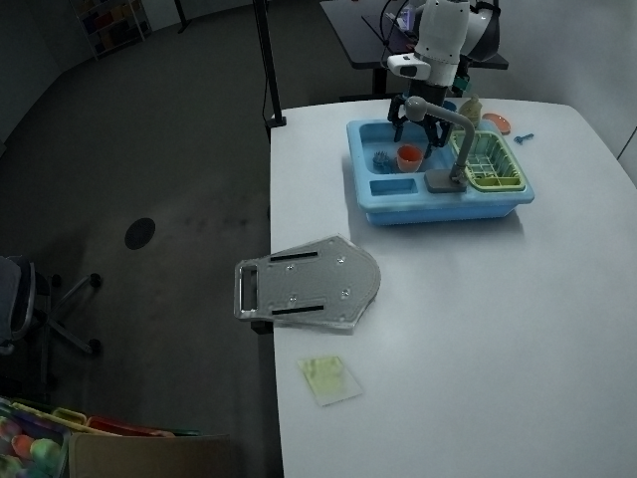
the orange cup at (405, 163) distance to camera (centimetres): 63.9
extra camera distance the point at (79, 398) compared to the grey toy faucet at (431, 178) (centimetres): 48.5
estimated depth of the point at (566, 212) (centimetres): 62.3
the thin rectangular sheet at (329, 378) observed depth (centimetres): 48.8
sensor-to-yellow green drainer basket at (513, 179) distance (centimetres): 56.2
